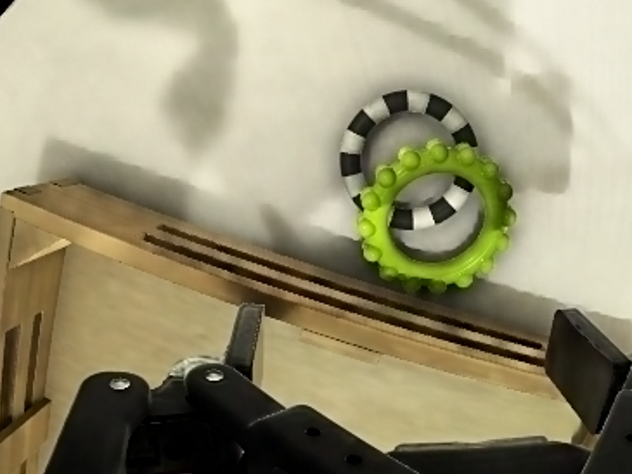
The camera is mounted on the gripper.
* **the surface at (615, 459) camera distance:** 8 centimeters
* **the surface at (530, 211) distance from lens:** 24 centimeters
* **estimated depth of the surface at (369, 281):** 26 centimeters
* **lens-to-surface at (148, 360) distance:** 28 centimeters
